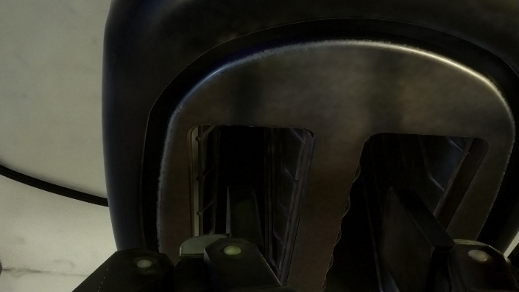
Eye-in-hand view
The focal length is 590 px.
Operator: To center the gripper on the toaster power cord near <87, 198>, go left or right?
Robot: Left.
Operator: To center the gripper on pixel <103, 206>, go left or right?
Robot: Left.
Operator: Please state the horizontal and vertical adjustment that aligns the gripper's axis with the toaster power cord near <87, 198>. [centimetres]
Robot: Left 13.9 cm, down 12.5 cm.
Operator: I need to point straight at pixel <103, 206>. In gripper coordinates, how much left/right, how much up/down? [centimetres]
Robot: Left 12.7 cm, down 13.2 cm.
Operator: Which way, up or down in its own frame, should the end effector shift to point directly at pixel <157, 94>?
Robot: Up.
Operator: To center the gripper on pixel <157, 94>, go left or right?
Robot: Left.
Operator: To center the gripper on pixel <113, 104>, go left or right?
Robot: Left.
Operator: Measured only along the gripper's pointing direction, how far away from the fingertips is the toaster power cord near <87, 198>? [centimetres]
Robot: Approximately 30.3 cm.
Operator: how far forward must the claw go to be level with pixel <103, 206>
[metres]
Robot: Approximately 0.305 m.
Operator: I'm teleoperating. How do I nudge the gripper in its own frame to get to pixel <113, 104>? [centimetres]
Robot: Left 5.9 cm, up 3.1 cm, forward 1.2 cm.
